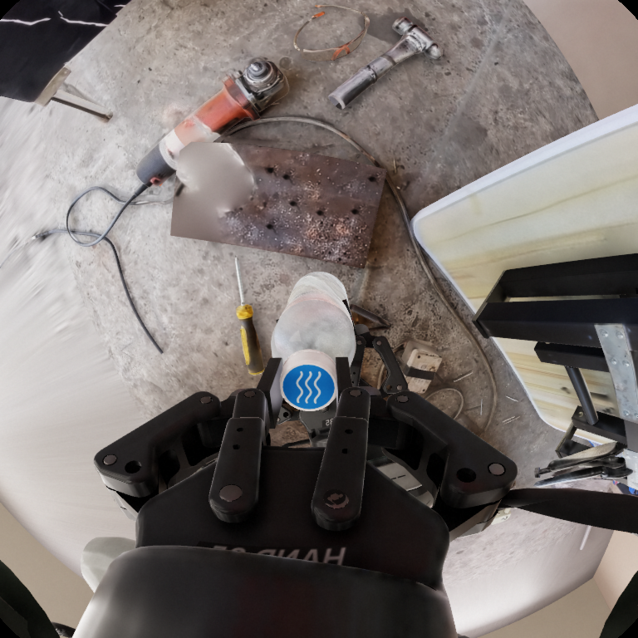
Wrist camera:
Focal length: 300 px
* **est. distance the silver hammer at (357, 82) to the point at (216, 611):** 52.1 centimetres
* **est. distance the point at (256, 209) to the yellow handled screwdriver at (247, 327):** 19.2 centimetres
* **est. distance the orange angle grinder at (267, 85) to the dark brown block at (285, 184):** 15.6 centimetres
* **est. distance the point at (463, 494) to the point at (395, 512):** 1.9 centimetres
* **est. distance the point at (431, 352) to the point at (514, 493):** 43.9 centimetres
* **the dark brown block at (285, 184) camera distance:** 39.0 centimetres
